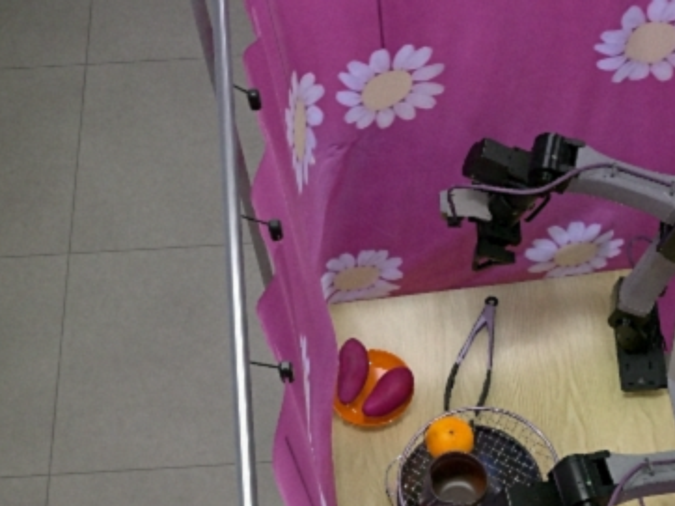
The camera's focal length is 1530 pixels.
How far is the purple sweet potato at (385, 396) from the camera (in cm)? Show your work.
Real size ≈ 11.3 cm
Edge pixels: (366, 416), (411, 371)
Size in pixels = √((411 − 366)² + (416 − 371)²) = 64 px
Distance from the camera = focal length × real size / size in pixels = 1530 × 11.3 / 64 = 270.1 cm
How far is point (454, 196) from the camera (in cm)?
241.3
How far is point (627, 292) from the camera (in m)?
2.548
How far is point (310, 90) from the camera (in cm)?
222.8
